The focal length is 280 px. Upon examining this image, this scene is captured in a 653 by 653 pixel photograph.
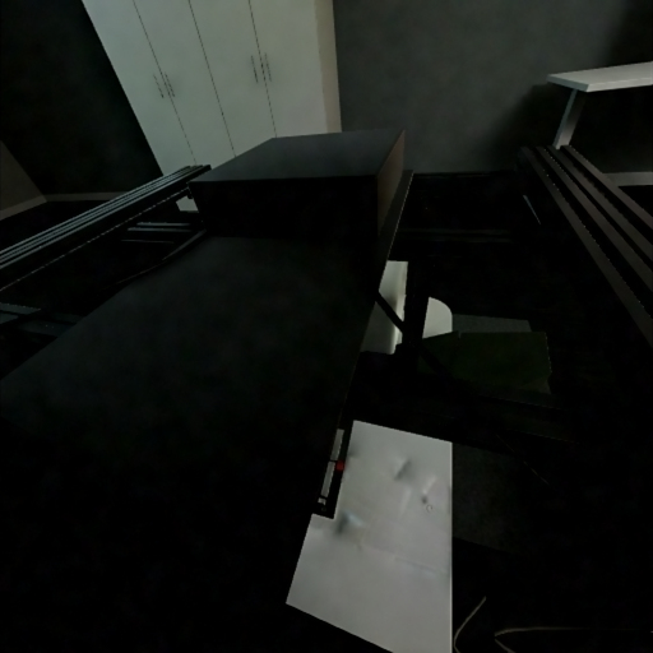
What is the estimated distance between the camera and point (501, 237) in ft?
1.03

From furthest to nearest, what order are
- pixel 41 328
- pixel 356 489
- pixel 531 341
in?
pixel 531 341
pixel 356 489
pixel 41 328

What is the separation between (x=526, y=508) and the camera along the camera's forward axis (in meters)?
0.76

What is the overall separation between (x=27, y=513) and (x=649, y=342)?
31.4 centimetres

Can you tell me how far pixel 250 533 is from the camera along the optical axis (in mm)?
129

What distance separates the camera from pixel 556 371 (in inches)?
41.32

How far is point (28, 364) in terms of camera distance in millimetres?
234

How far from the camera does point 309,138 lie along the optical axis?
1.474ft

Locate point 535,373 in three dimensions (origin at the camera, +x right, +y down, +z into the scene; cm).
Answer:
(35.6, 8.0, 48.1)

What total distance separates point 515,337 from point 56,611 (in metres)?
0.64

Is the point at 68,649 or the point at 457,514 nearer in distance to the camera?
the point at 68,649

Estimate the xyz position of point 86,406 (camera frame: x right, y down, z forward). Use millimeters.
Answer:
(-166, 55, 195)

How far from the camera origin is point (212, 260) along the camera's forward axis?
33.1 cm

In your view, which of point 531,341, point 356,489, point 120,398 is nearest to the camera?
point 120,398

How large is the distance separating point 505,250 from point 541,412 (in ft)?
0.66

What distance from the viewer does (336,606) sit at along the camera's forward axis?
328mm

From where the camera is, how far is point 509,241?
0.30 m

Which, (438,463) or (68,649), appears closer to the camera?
(68,649)

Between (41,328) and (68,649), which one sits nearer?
(68,649)

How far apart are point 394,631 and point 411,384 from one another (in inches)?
12.62

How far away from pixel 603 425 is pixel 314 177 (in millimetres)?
297

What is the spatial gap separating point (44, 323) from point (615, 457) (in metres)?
0.48

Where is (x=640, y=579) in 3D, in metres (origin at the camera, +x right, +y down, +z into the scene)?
(0.712, 0.574, 0.638)
